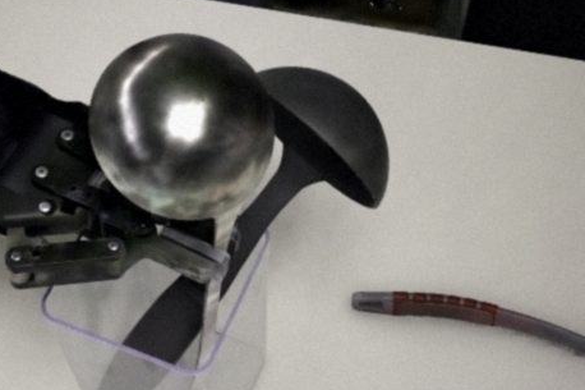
the silver ladle located at (x=189, y=173)_width = 3.5 in.
sensor-to-silver ladle located at (x=189, y=173) distance = 20.3 in.
